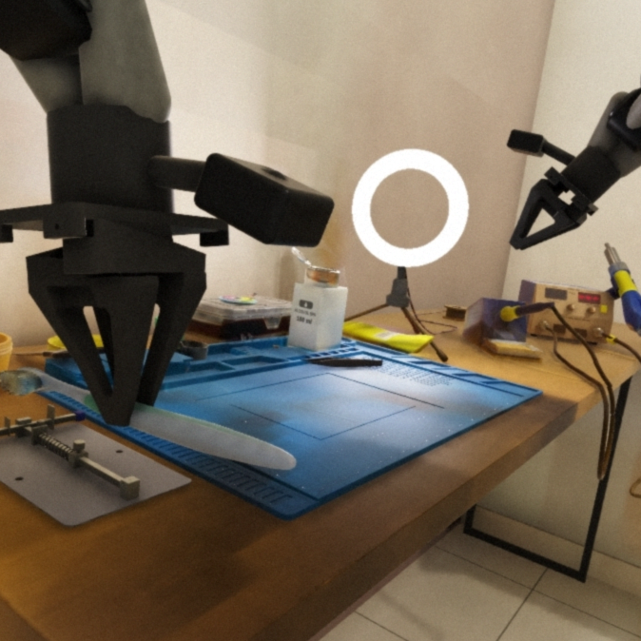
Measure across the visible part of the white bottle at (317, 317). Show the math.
Real size ≈ 6.9 cm
Edges: (291, 315), (344, 321)
Size in pixels = √((344 − 291)² + (321 − 315)²) = 53 px
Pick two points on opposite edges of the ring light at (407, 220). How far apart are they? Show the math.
Real size ≈ 21.9 cm
Edges: (394, 307), (419, 150)
Size in pixels = √((419 − 394)² + (307 − 150)²) = 159 px
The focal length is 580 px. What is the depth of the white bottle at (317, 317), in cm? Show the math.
Distance = focal length × real size / size in pixels = 580 × 6.9 / 53 = 75.5 cm
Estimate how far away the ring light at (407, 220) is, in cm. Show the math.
Distance = focal length × real size / size in pixels = 580 × 21.9 / 159 = 79.9 cm
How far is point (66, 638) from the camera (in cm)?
21.1
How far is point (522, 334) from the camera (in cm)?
92.5
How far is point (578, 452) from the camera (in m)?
1.68
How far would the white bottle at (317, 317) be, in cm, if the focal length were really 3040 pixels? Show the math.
Distance = focal length × real size / size in pixels = 3040 × 6.9 / 53 = 395.8 cm
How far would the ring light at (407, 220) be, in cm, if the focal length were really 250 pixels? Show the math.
Distance = focal length × real size / size in pixels = 250 × 21.9 / 159 = 34.4 cm
